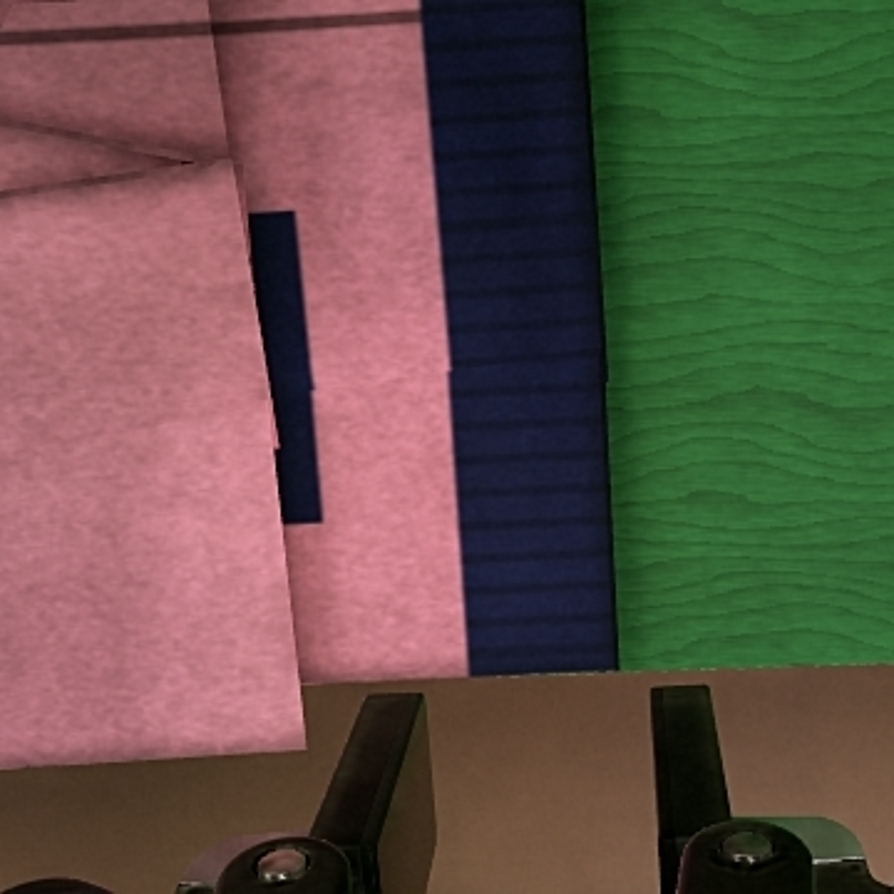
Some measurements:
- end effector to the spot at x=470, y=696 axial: 0.193 metres
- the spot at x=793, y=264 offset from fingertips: 0.046 metres right, then 0.048 metres up, then 0.124 metres forward
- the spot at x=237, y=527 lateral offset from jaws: 0.068 metres left
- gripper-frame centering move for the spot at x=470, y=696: 0.031 metres left, then 0.081 metres down
